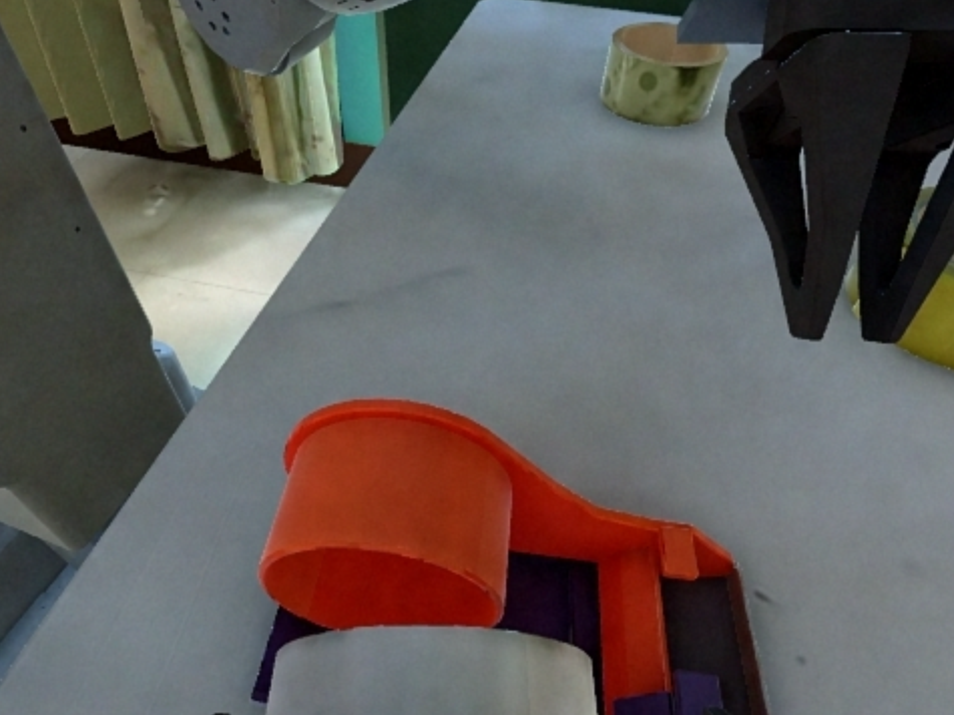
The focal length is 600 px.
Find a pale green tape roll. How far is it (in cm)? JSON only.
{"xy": [643, 63], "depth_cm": 44.6}
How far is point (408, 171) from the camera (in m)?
0.422
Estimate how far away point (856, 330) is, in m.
0.327
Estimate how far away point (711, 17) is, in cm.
18.3
